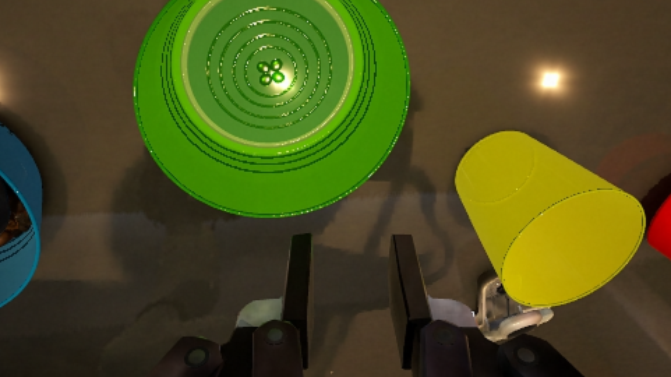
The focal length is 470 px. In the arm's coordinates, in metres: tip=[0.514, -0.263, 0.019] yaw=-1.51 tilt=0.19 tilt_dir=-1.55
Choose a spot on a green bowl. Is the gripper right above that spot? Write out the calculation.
Green bowl: at (239, 55)
Spot straight below the gripper: (301, 113)
Gap right in the image ≈ -0.030 m
Gap up in the image ≈ 0.034 m
Image right, in the arm's axes = (cos(yaw), sin(yaw)) = (cos(-1.51), sin(-1.51)) = (0.061, -0.998)
Image up, in the arm's axes = (-sin(yaw), cos(yaw)) = (0.998, 0.061)
Move = gap right · image right + gap up · image up = -0.030 · (0.061, -0.998) + 0.034 · (0.998, 0.061) = (0.032, 0.032) m
Target = tip + move = (0.514, -0.263) + (0.032, 0.032) = (0.546, -0.231) m
Distance to move = √(0.032² + 0.032²) = 0.045 m
Lined up (within 0.02 m)? 0.045 ≥ 0.02, so no
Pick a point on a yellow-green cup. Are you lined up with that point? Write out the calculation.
Yellow-green cup: at (592, 231)
Spot straight below the gripper: (301, 113)
Gap right in the image ≈ 0.159 m
Gap up in the image ≈ -0.062 m
Image right, in the arm's axes = (cos(yaw), sin(yaw)) = (cos(-1.51), sin(-1.51)) = (0.061, -0.998)
Image up, in the arm's axes = (-sin(yaw), cos(yaw)) = (0.998, 0.061)
Move = gap right · image right + gap up · image up = 0.159 · (0.061, -0.998) + (-0.062) · (0.998, 0.061) = (-0.052, -0.162) m
Target = tip + move = (0.514, -0.263) + (-0.052, -0.162) = (0.462, -0.425) m
Distance to move = √((-0.052)² + (-0.162)²) = 0.170 m
Lined up (within 0.02 m)? 0.170 ≥ 0.02, so no
